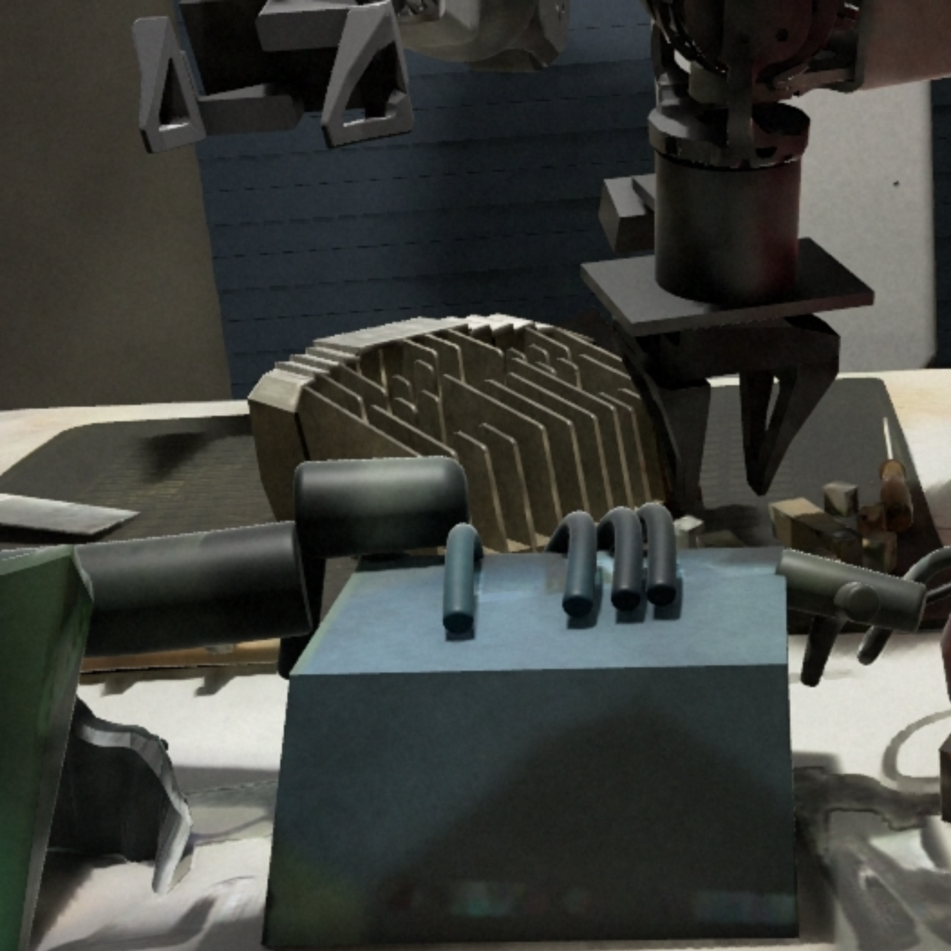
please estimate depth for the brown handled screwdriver That's 90.0 cm.
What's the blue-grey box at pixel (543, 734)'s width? Something like 14.5 cm.
